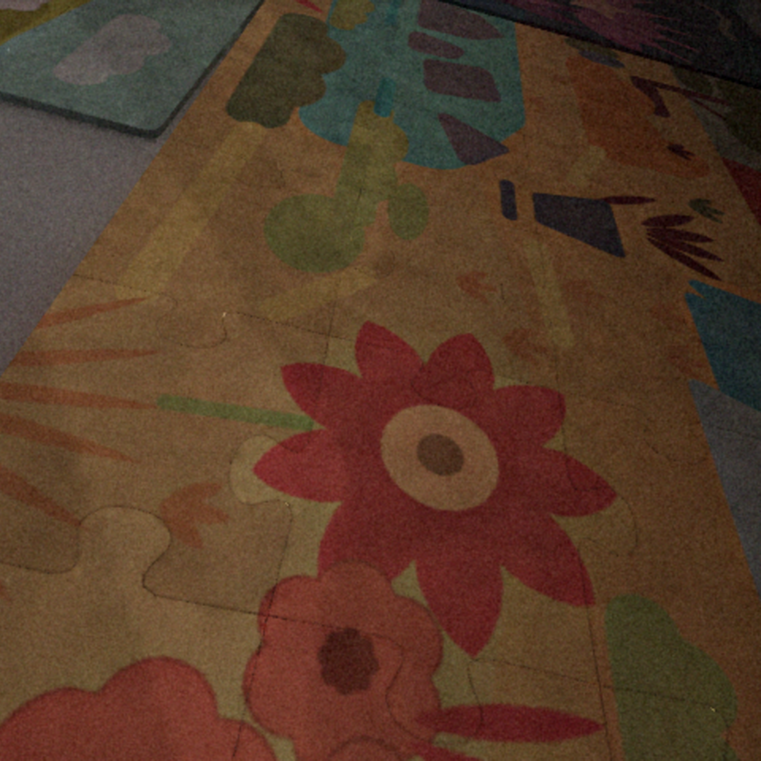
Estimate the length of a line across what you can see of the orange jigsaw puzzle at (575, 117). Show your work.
Physical span ≈ 6.4 cm
Endpoints: (490, 94), (672, 143)
Span in pixels = √((672 - 490)² + (143 - 94)²) = 188 px
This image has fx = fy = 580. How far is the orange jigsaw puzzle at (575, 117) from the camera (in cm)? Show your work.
Distance = focal length × physical span / span in pixels = 580 × 6.4 / 188 = 19.7 cm
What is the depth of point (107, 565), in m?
0.074
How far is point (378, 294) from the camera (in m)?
0.117
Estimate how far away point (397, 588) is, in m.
0.079
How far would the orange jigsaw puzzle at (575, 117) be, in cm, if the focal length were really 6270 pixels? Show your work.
Distance = focal length × physical span / span in pixels = 6270 × 6.4 / 188 = 213.4 cm
